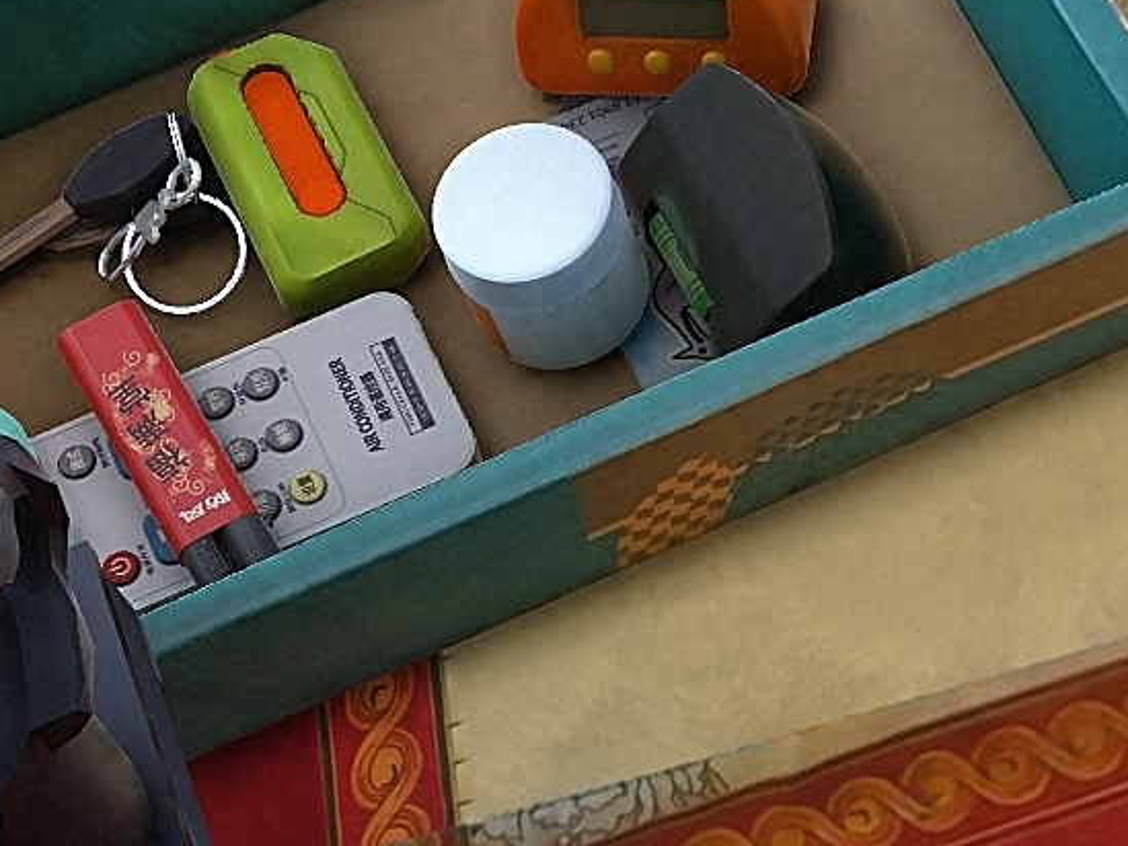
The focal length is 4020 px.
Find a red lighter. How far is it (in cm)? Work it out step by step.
Location: (200, 493)
Endpoints: (125, 468), (207, 421)
Size in the image = √((207 − 125)² + (468 − 421)²) = 95 px
True size ≈ 2.1 cm
Distance from the camera = focal length × true size ÷ size in the image = 4020 × 2.1 ÷ 95 = 88.9 cm
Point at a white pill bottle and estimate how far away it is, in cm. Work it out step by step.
Location: (609, 321)
Endpoints: (491, 341), (648, 272)
Size in the image = √((648 − 491)² + (341 − 272)²) = 171 px
True size ≈ 3.9 cm
Distance from the camera = focal length × true size ÷ size in the image = 4020 × 3.9 ÷ 171 = 91.7 cm
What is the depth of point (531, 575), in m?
0.879
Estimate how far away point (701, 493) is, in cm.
88.0
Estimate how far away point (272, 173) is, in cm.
94.4
